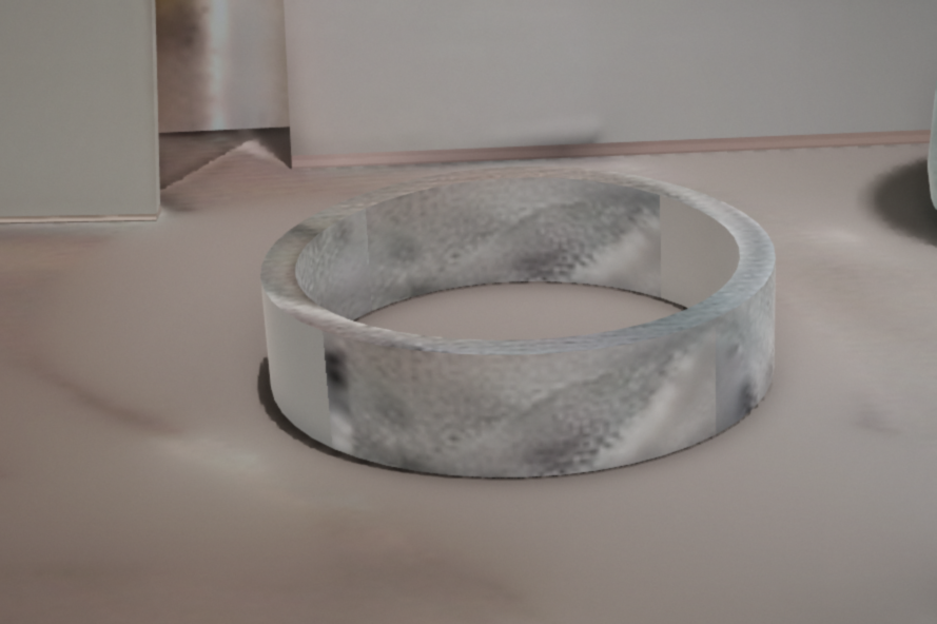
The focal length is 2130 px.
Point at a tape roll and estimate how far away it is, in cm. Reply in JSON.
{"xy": [313, 267], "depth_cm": 38.4}
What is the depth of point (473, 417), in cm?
33.6
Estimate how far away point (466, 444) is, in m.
0.339
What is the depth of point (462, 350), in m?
0.333
